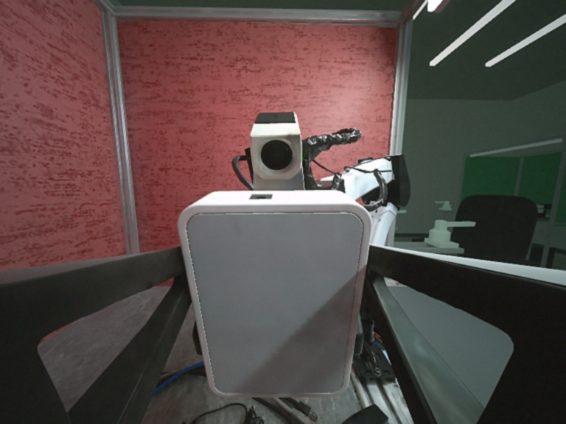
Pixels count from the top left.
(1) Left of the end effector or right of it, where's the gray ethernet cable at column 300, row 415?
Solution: right
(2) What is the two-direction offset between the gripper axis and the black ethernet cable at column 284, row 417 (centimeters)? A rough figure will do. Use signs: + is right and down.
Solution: [0, 35]
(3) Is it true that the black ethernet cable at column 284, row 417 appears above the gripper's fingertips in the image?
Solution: no
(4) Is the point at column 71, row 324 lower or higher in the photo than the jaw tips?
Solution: lower
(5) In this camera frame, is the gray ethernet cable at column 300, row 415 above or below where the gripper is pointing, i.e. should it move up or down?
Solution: down
